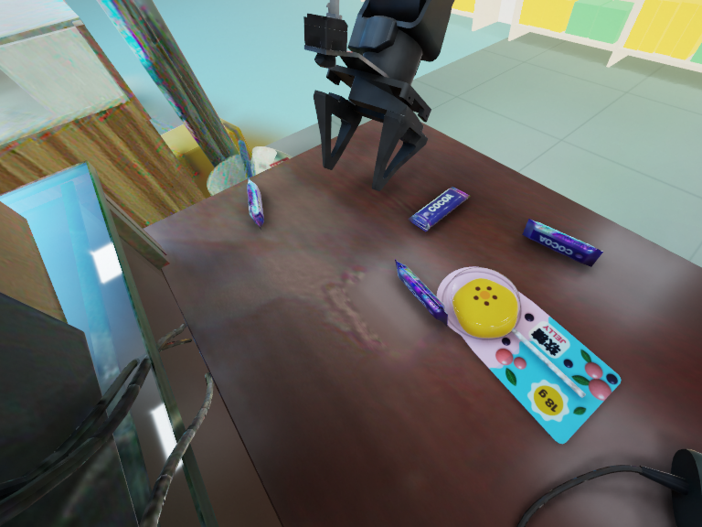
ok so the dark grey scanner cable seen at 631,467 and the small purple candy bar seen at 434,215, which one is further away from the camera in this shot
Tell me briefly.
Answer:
the small purple candy bar
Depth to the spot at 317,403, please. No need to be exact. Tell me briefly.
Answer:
Roughly 24 cm from the viewpoint.
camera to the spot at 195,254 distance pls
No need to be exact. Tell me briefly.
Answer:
Around 37 cm.
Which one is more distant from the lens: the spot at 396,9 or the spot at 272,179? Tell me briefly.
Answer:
It would be the spot at 272,179.
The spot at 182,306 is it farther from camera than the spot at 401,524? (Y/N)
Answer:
Y.
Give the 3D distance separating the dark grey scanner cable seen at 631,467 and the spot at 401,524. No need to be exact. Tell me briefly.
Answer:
Around 15 cm, point to point.
